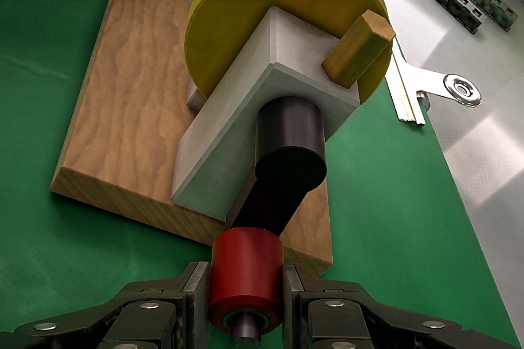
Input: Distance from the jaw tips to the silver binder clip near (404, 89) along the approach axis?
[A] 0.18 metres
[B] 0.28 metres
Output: [A]
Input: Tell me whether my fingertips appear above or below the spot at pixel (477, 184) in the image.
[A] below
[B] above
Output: [A]
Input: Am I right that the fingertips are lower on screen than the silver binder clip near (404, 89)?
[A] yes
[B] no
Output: [A]
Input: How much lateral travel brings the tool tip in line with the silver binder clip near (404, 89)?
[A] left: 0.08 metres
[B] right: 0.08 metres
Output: [B]
